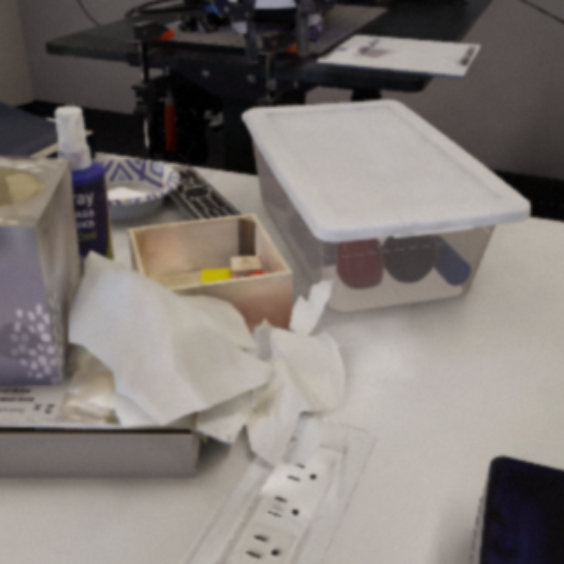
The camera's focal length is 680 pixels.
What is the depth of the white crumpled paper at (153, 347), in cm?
49.1
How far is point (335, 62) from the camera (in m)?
0.95
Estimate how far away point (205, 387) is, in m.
0.47
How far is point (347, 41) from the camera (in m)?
1.08
